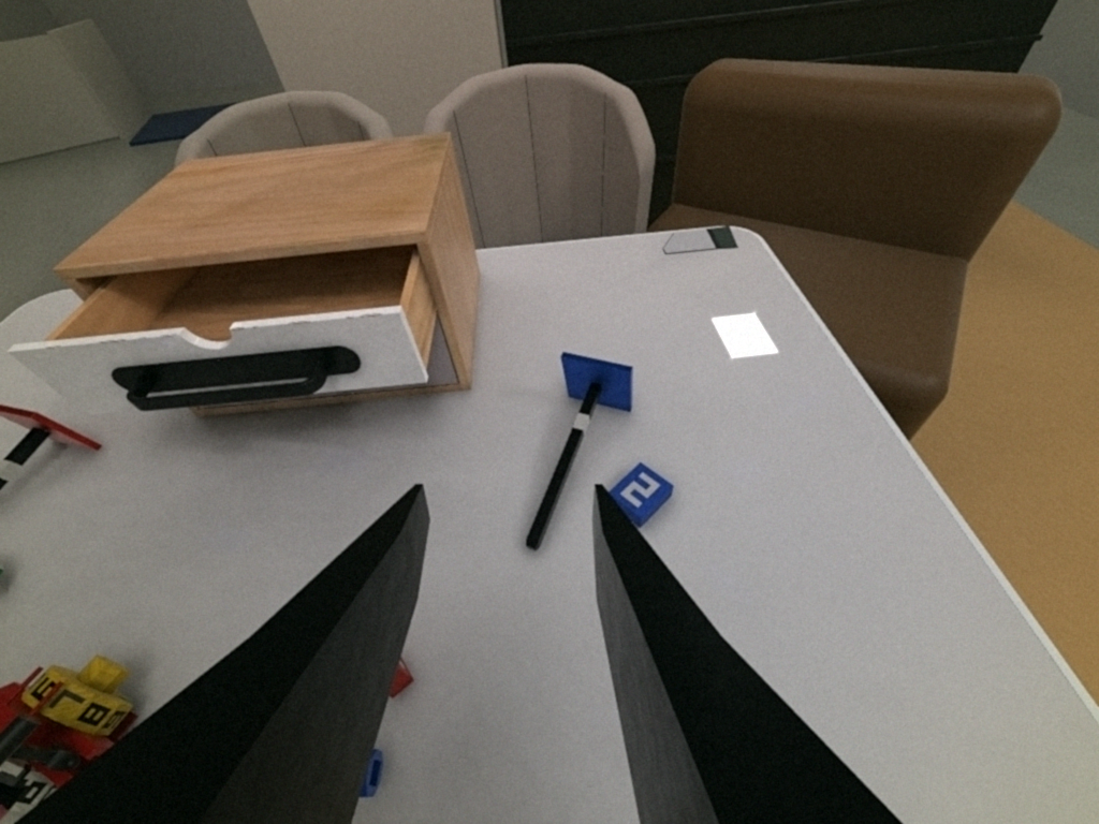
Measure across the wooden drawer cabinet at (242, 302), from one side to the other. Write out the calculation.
True size ~ 32.0 cm
Opposite edges: (227, 155), (253, 410)
Size in the image = sqrt((253 - 227)**2 + (410 - 155)**2) = 256 px
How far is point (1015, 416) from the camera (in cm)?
138.5
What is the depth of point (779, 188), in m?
1.115
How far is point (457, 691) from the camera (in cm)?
35.5
